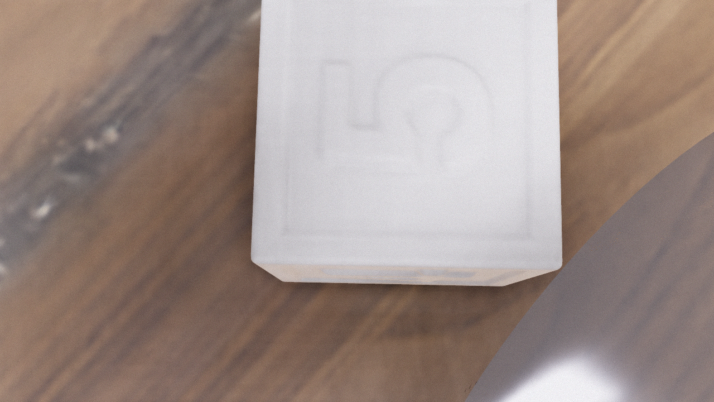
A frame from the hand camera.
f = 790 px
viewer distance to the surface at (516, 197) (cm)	13
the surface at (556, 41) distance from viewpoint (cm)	13
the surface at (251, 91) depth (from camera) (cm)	19
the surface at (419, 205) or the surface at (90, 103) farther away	surface at (90, 103)
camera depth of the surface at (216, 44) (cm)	19
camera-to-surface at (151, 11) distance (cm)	19
